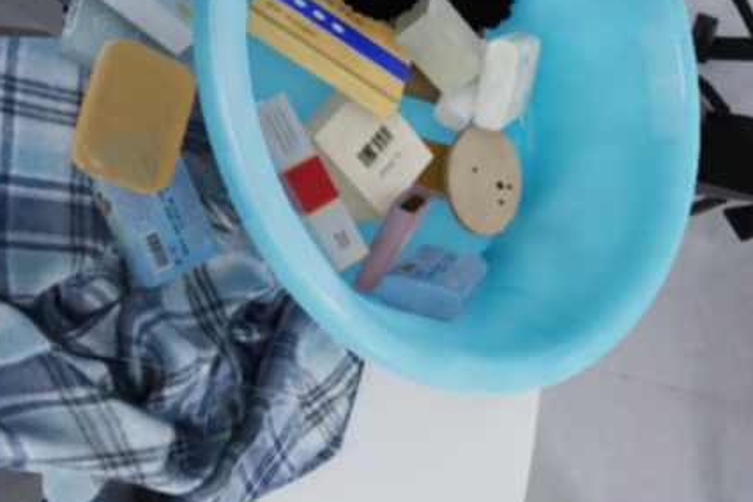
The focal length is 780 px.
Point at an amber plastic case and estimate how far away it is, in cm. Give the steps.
Location: (126, 147)
Edge pixels: (114, 183), (154, 49)
Apparent span = sqrt((154 - 114)^2 + (183 - 49)^2) = 140 px
Physical span ≈ 6.5 cm
Distance from the camera = focal length * physical span / apparent span = 780 * 6.5 / 140 = 36.2 cm
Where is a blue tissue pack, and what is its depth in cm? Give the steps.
Location: (460, 278)
Edge pixels: (387, 270), (477, 292)
Apparent span = sqrt((477 - 387)^2 + (292 - 270)^2) = 93 px
Physical span ≈ 5.5 cm
Distance from the camera = focal length * physical span / apparent span = 780 * 5.5 / 93 = 46.1 cm
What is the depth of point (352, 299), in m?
0.337
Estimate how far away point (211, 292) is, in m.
0.424
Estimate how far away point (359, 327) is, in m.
0.338
